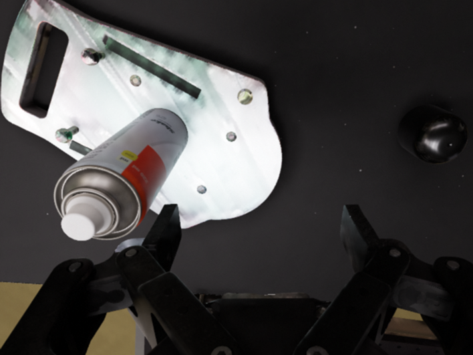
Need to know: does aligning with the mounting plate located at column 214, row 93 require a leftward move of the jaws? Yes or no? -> Yes
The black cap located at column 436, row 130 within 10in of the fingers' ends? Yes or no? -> Yes
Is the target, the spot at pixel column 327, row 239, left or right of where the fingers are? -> right
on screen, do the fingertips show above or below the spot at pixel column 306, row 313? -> Above
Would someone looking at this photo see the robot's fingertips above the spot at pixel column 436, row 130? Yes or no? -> No
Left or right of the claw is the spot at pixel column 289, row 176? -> right
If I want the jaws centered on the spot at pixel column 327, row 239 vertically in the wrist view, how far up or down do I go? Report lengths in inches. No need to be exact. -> 6 down
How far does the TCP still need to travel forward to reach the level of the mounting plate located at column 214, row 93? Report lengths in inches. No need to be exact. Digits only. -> 6
